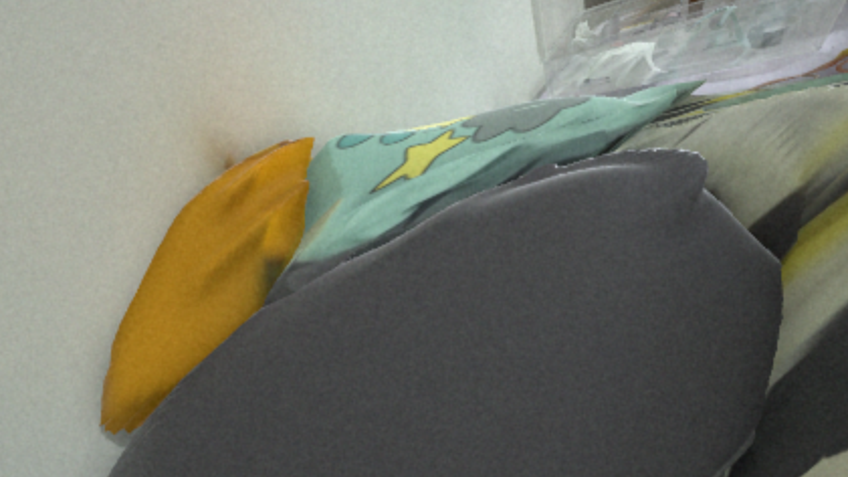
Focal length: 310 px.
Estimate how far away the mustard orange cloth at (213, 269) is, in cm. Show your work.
Actual size ≈ 18.0 cm
Edges: (113, 432), (293, 141)
Size in the image = √((293 − 113)² + (432 − 141)²) = 342 px
Depth = focal length × actual size ÷ size in the image = 310 × 18.0 ÷ 342 = 16.3 cm
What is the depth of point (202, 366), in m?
0.152
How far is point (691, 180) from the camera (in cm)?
9.1
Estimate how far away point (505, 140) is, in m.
0.171
